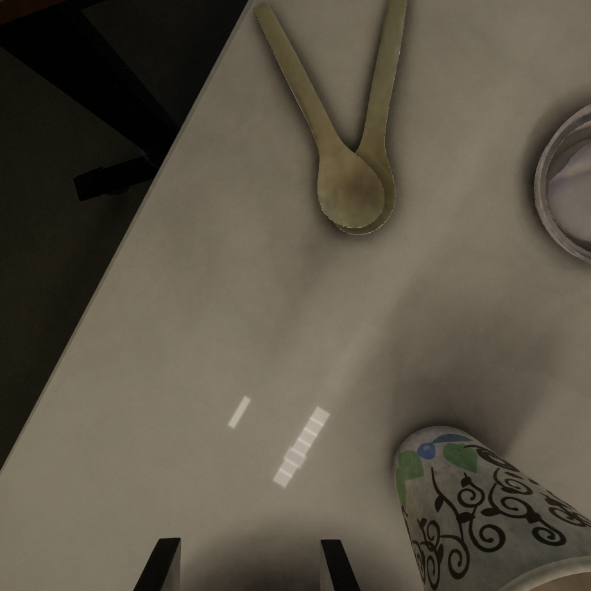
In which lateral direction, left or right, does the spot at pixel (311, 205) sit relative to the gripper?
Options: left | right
right
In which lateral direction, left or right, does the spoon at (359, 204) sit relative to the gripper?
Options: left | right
right
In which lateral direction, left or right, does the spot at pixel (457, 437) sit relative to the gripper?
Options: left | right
right
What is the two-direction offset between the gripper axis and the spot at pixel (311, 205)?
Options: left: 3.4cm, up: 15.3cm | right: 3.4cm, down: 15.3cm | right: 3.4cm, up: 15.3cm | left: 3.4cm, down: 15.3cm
right: 3.4cm, up: 15.3cm
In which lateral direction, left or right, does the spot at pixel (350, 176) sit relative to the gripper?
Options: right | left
right
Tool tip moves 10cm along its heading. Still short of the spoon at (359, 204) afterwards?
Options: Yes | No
No
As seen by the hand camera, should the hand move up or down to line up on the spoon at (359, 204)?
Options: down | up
up
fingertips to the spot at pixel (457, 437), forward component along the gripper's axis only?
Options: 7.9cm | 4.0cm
7.9cm
